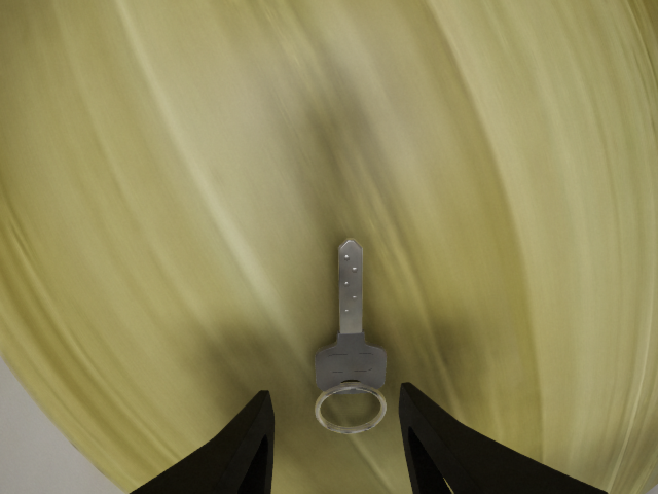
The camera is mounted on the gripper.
From the hand camera, give pixel (365,96)'s vertical offset from the gripper centerline.
You need 0.094 meters up.
how much to move the arm left or right and up or down so it lines up with the keyring
0.011 meters right and 0.003 meters up should do it.
Does pixel (489,10) appear on the left or right relative to the tool tip?
It's right for pixel (489,10).
Please say whether pixel (599,482) lies to the right of the robot's hand.
Yes
Sideways distance, fingertips to pixel (365,96)?
Should be 0.009 meters right.
how about pixel (489,10), up or down from the tool axis in the gripper cam?
Up.
